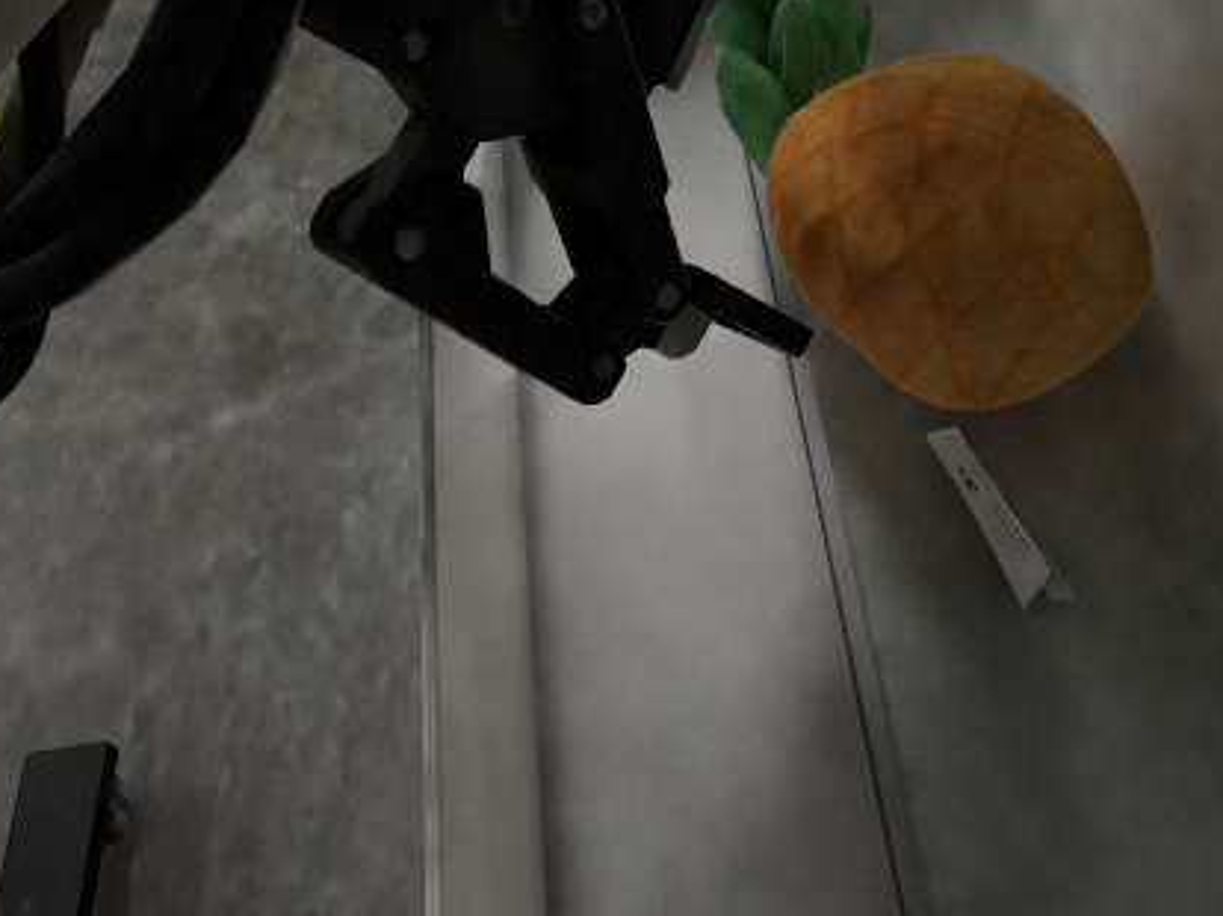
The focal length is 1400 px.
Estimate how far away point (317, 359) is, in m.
1.47
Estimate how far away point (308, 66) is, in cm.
173.4
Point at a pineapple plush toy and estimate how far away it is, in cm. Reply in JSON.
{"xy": [991, 193], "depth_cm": 30.7}
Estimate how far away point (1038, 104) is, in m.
0.32
